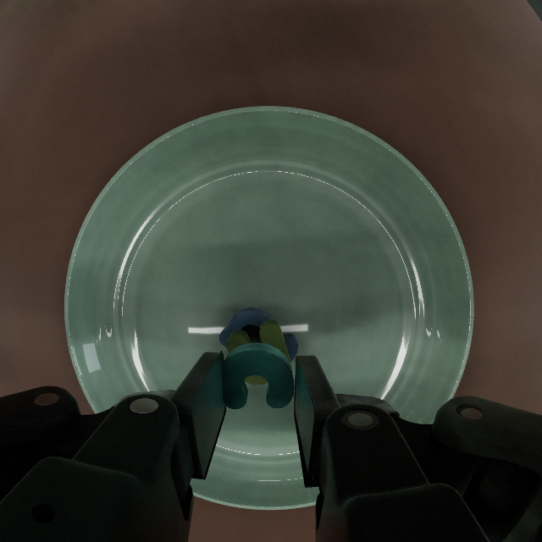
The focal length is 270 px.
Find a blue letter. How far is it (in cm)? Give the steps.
Location: (248, 318)
Opposite edges: (219, 337), (264, 310)
Size in pixels = √((264 − 219)² + (337 − 310)²) = 52 px
True size ≈ 2.3 cm
Depth = focal length × true size ÷ size in pixels = 270 × 2.3 ÷ 52 = 11.9 cm
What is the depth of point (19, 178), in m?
0.132
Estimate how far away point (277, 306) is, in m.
0.126
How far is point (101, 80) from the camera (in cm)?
13.2
